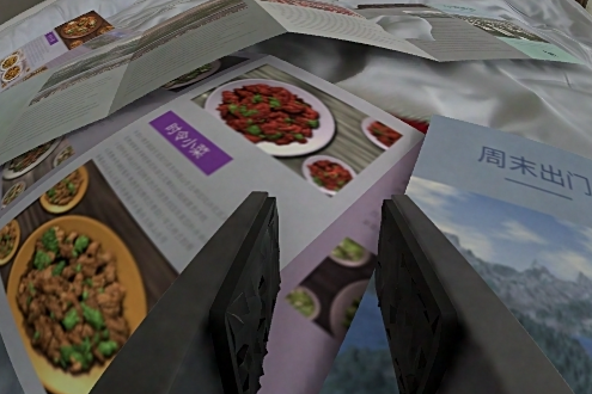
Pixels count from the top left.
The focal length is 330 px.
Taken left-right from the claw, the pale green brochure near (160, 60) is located 12 centimeters left.
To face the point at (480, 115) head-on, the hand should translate 11 centimeters right and 3 centimeters up.
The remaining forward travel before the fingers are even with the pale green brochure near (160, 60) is 16 centimeters.
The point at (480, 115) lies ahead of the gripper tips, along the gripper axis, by 15 centimeters.
